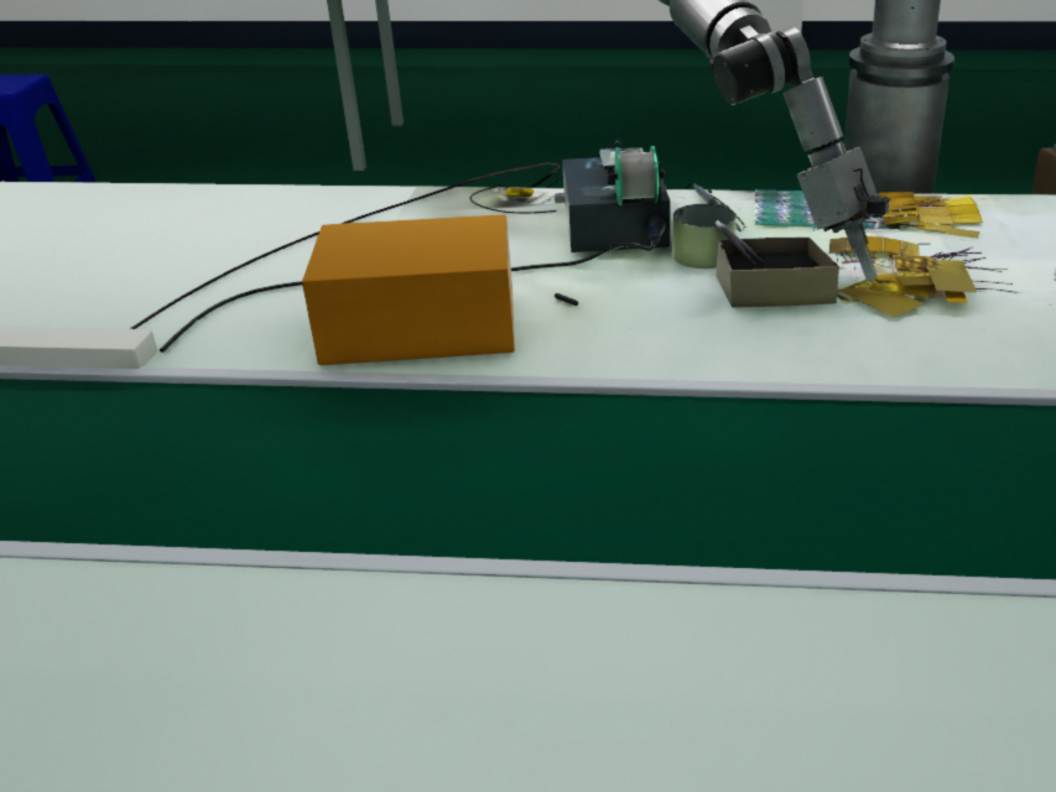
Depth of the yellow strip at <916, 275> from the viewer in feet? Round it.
5

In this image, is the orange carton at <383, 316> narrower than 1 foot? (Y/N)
Y.

